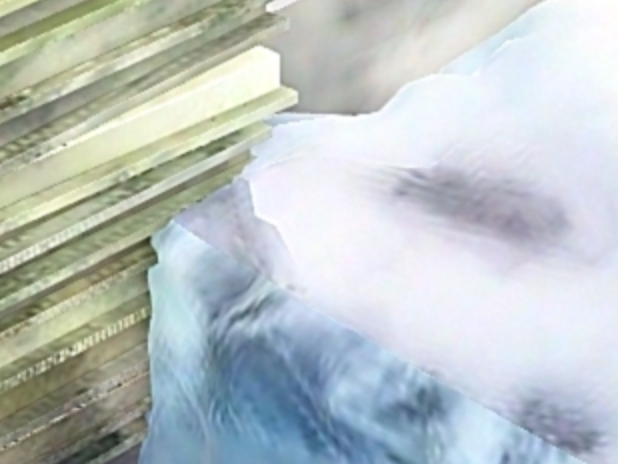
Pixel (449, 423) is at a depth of 80.2 centimeters.
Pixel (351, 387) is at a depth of 82.4 centimeters.
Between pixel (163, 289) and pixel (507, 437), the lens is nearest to pixel (507, 437).
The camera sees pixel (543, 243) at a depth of 89.7 centimeters.
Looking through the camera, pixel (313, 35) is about 109.2 centimeters away.
